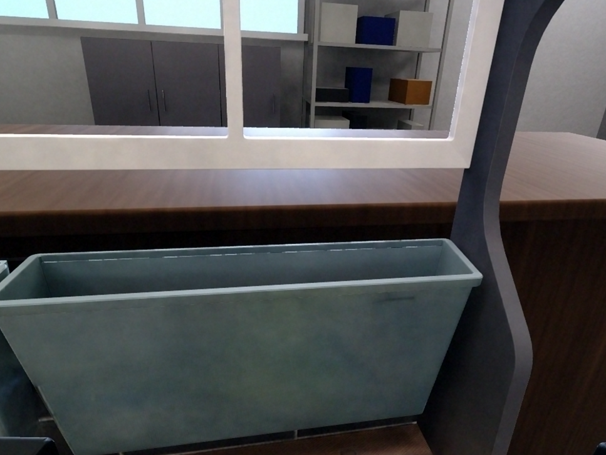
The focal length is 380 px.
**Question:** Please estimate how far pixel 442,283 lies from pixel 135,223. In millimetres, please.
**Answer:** 266 mm.

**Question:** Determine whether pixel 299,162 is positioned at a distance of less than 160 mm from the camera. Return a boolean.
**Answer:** False

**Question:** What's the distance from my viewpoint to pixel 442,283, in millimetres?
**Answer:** 209 mm.

